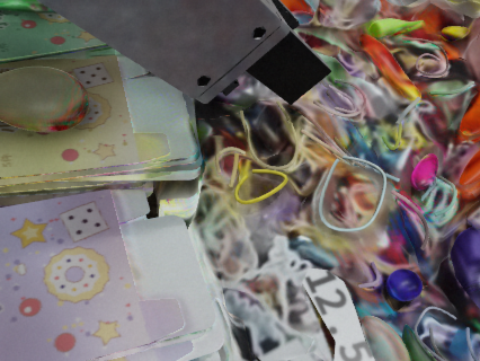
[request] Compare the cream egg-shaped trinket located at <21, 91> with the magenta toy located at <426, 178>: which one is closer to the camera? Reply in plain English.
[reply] The cream egg-shaped trinket is closest.
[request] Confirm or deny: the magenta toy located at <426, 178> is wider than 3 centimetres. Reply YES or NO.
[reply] NO.
